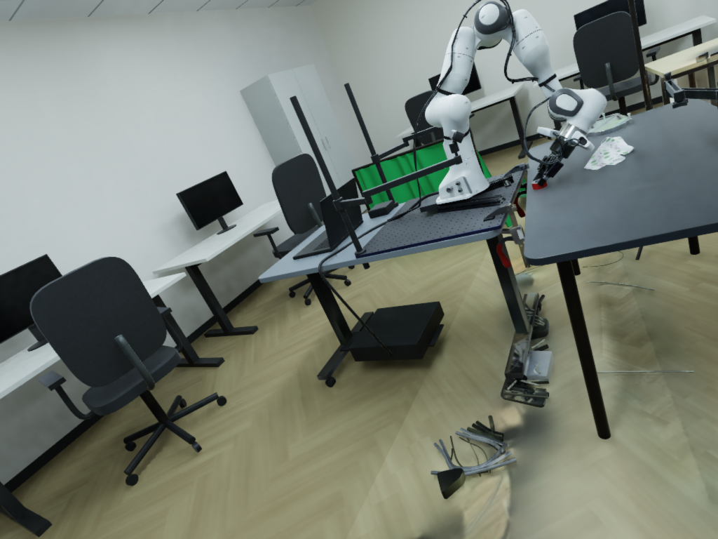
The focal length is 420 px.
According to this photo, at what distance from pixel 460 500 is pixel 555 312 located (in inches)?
43.08

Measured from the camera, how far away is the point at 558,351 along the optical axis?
1.850 meters

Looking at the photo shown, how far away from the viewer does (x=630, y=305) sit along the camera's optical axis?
1933 millimetres

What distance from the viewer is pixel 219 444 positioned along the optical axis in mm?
2238

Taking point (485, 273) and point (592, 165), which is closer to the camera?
point (592, 165)

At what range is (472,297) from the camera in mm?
2560

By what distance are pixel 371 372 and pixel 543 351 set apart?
88.3 cm

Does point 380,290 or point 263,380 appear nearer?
point 263,380

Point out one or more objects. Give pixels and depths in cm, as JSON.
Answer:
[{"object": "white crumpled cloth", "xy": [601, 155], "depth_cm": 158.3}]

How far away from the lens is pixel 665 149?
4.729 ft

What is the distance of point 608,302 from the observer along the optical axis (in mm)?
2016

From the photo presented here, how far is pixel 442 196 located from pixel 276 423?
4.667 ft

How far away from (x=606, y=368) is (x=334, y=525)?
119.1 cm

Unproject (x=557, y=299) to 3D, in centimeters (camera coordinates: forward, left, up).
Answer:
(219.6, -103.3, -15.5)

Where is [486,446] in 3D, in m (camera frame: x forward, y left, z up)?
(1.562, -0.470, -0.652)

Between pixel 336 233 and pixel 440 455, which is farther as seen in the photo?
pixel 336 233

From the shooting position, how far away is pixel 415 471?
62.49 inches

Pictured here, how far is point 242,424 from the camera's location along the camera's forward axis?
231.6 cm
